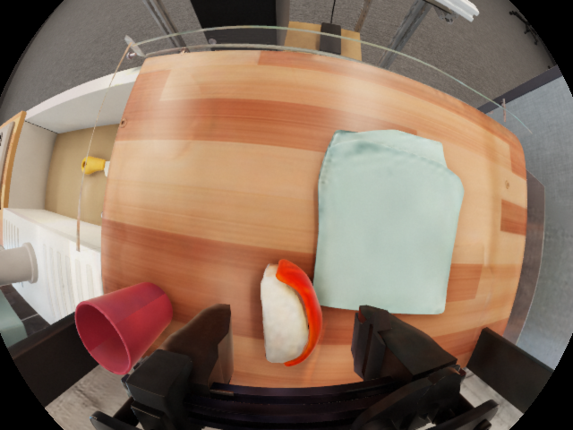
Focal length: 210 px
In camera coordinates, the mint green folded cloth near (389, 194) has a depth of 0.114 m.
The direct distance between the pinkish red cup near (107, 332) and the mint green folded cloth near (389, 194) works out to 0.186 m.
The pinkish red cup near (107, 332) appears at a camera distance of 0.081 m.
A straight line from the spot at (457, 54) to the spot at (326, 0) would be 0.775 m long.
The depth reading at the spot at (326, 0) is 0.657 m.
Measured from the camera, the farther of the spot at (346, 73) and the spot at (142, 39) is the spot at (142, 39).
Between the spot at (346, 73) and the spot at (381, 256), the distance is 0.121 m.
